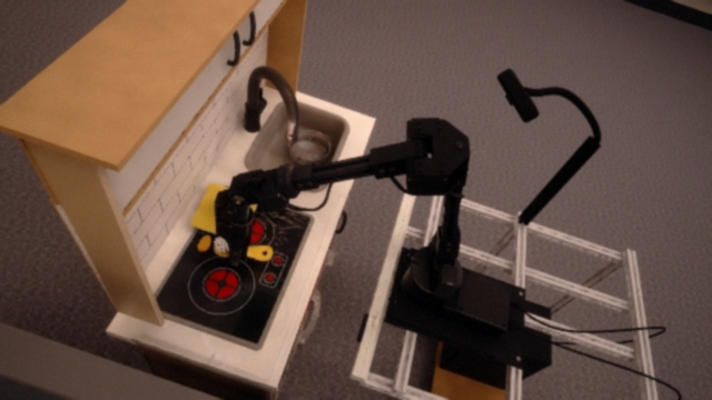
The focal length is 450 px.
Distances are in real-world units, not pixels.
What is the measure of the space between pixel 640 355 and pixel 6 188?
1.840 metres

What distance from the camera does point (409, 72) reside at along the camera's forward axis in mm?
2294

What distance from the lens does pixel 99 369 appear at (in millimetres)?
447

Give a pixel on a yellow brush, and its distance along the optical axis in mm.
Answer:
(256, 250), 766 mm

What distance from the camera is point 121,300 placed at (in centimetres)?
65.8

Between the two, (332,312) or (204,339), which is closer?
(204,339)

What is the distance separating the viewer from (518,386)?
0.765 m

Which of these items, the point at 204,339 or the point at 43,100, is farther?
the point at 204,339

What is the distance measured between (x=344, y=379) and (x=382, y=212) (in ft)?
2.103

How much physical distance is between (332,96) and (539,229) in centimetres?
130.3

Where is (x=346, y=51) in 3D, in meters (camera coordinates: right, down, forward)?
(-0.048, -0.759, 2.292)

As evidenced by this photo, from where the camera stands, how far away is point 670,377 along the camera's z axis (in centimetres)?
156.4

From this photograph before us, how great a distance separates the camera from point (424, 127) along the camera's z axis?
54.8 centimetres

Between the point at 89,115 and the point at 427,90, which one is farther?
the point at 427,90

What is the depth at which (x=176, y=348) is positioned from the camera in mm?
694

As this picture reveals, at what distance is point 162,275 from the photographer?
2.486 feet

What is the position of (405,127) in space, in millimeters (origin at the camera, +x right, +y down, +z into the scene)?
(226, -332, 2047)

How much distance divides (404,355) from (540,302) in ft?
3.496
